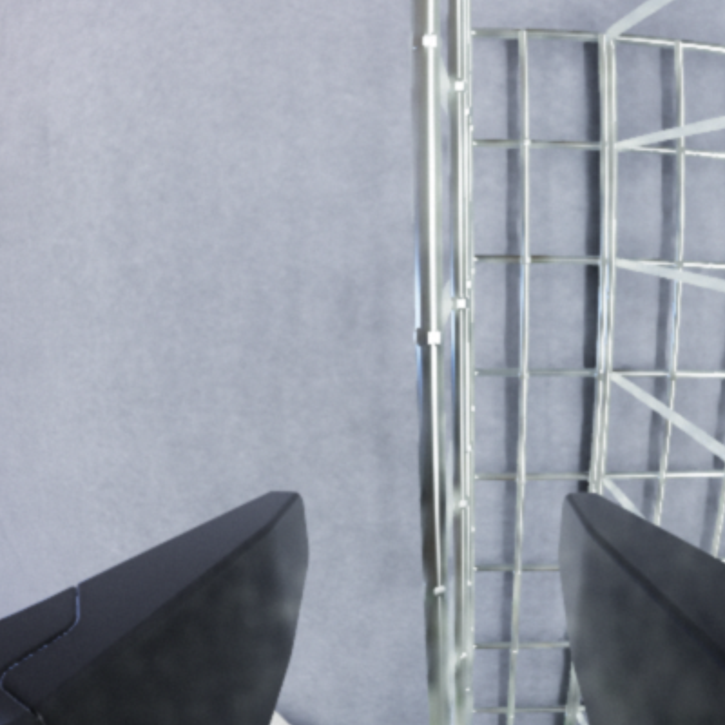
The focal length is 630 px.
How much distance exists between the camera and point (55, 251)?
0.577ft

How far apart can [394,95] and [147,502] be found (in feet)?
0.462

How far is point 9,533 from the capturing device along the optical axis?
0.205 meters

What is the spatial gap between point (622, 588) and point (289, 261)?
13.1 cm

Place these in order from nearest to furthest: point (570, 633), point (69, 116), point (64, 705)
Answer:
point (64, 705) < point (570, 633) < point (69, 116)

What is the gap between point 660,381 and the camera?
153mm

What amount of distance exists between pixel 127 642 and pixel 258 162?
0.462 ft

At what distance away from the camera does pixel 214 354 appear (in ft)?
0.569

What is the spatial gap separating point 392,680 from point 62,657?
0.585ft

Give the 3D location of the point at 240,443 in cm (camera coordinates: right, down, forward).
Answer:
(-3.6, 2.3, 17.8)

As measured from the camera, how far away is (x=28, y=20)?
0.530ft

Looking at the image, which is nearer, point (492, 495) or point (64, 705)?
point (64, 705)

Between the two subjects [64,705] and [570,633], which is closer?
[64,705]

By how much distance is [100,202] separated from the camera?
0.170 meters

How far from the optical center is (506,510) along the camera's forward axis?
6.64 inches

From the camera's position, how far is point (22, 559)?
207mm

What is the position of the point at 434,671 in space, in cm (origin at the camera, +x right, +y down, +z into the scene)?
(0.8, 3.8, 7.0)

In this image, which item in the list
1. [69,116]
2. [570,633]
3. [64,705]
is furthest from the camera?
[69,116]

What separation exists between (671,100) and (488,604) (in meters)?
0.153

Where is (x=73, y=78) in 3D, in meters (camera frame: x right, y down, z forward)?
(-0.089, -0.085, 0.163)

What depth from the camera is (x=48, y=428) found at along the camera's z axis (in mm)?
190

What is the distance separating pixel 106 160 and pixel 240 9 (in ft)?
0.185
